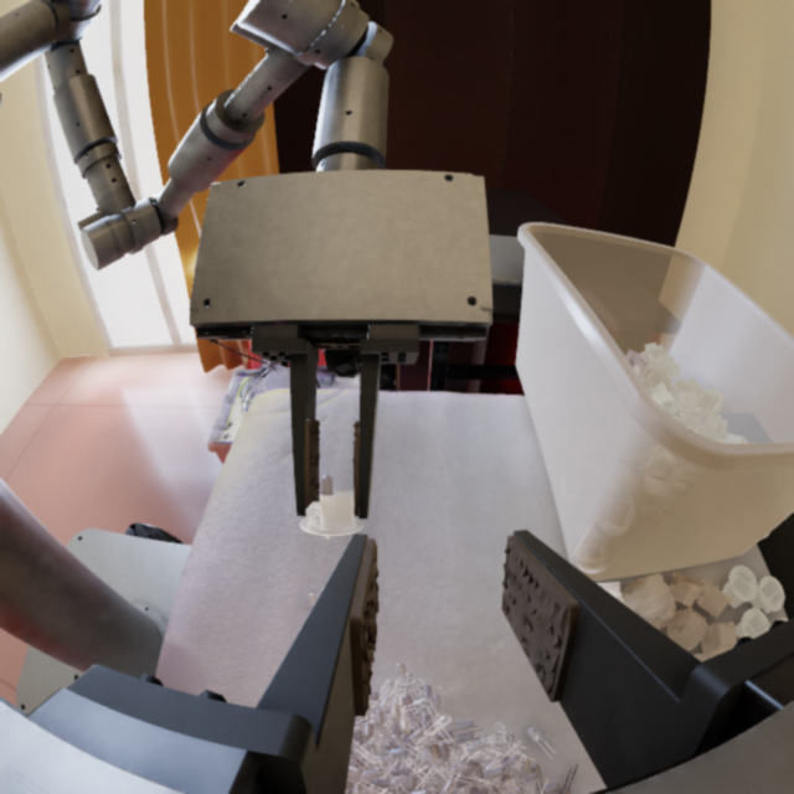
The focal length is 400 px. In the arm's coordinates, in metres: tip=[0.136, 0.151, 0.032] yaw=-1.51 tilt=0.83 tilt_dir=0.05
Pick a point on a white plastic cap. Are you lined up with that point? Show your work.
White plastic cap: pixel (768, 588)
Where the gripper would land, going straight down: (419, 661)
Gap right in the image ~ 0.264 m
Gap up in the image ~ -0.005 m (as if seen from straight overhead; perspective puts the point's pixel above the landing spot)
Image right, in the arm's axes = (cos(yaw), sin(yaw)) = (cos(-1.51), sin(-1.51)) = (0.061, -0.998)
Image up, in the arm's axes = (-sin(yaw), cos(yaw)) = (0.998, 0.061)
Move = gap right * image right + gap up * image up = 0.264 * (0.061, -0.998) + (-0.005) * (0.998, 0.061) = (0.011, -0.264) m
Target = tip + move = (0.136, 0.151) + (0.011, -0.264) = (0.147, -0.113) m
Distance to move = sqrt(0.011**2 + (-0.264)**2) = 0.264 m
Lined up (within 0.02 m)? 0.264 >= 0.02, so no
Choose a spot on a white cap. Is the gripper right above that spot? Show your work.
White cap: pixel (343, 520)
Where the gripper would land, going straight down: (419, 661)
Gap right in the image ~ -0.036 m
Gap up in the image ~ 0.047 m
Image right, in the arm's axes = (cos(yaw), sin(yaw)) = (cos(-1.51), sin(-1.51)) = (0.061, -0.998)
Image up, in the arm's axes = (-sin(yaw), cos(yaw)) = (0.998, 0.061)
Move = gap right * image right + gap up * image up = -0.036 * (0.061, -0.998) + 0.047 * (0.998, 0.061) = (0.045, 0.039) m
Target = tip + move = (0.136, 0.151) + (0.045, 0.039) = (0.181, 0.190) m
Distance to move = sqrt(0.045**2 + 0.039**2) = 0.060 m
Lined up (within 0.02 m)? 0.060 >= 0.02, so no
